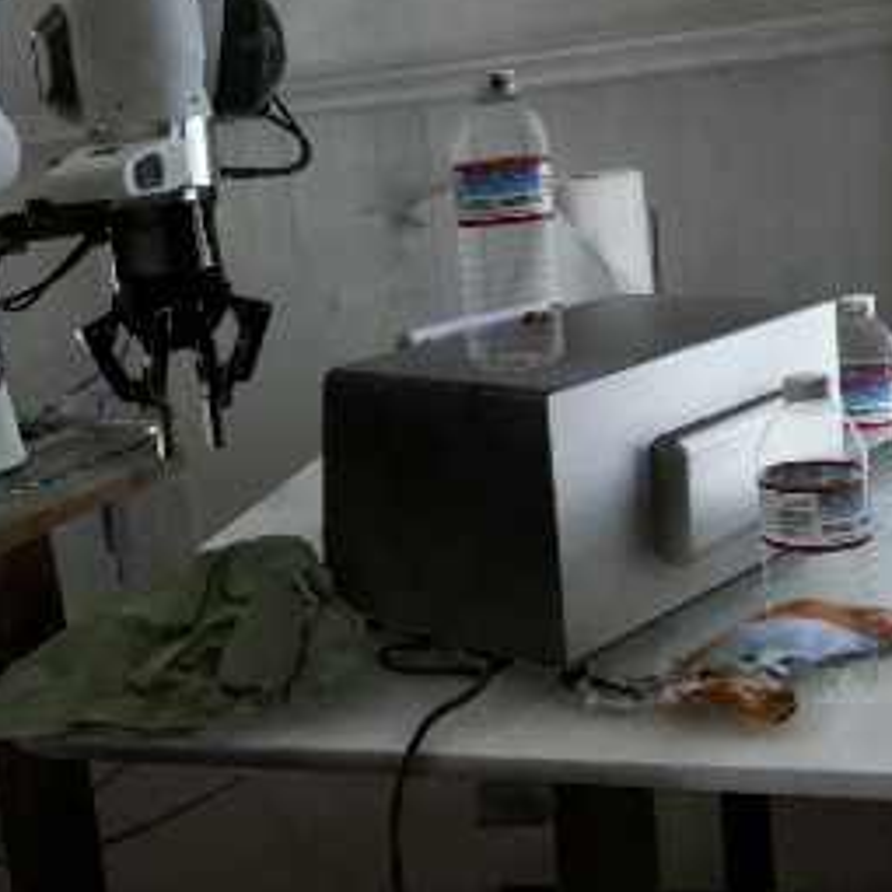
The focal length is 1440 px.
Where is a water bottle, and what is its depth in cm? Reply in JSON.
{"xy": [799, 515], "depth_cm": 85.0}
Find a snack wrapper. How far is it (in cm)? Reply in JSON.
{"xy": [645, 701], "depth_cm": 88.6}
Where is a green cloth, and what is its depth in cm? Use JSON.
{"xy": [204, 659], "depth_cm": 97.4}
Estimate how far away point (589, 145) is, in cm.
238.4
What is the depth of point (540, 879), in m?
2.114
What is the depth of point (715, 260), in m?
2.355
